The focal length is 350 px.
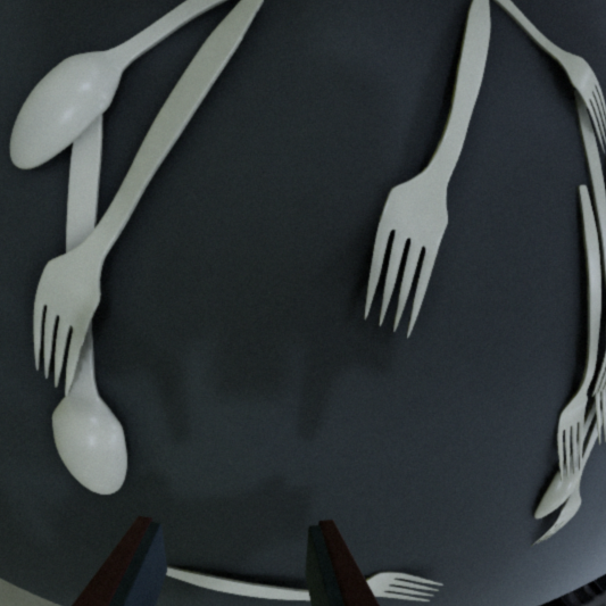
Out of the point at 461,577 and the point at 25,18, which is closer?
the point at 25,18

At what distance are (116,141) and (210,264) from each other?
0.056m

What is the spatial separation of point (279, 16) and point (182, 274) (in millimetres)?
105

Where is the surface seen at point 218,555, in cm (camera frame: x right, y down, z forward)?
(-3.8, 12.9, 14.5)

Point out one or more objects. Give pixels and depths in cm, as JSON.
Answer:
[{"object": "white plastic spoon", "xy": [94, 463], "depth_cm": 11.1}, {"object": "white plastic fork", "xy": [283, 591], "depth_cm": 14.6}]

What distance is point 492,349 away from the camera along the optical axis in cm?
14.4

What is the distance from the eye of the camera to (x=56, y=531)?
0.422ft

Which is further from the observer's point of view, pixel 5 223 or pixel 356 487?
pixel 356 487

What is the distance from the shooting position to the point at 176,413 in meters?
0.126

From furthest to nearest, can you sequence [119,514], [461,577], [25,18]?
[461,577] → [119,514] → [25,18]

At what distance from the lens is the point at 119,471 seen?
119mm

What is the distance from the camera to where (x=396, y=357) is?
5.34 inches

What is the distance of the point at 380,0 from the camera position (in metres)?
0.106

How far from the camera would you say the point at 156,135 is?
0.332 feet

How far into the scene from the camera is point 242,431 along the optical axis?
13.1cm

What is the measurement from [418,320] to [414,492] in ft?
0.294

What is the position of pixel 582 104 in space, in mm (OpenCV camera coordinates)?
(153, -102, 127)

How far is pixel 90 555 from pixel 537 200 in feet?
0.948
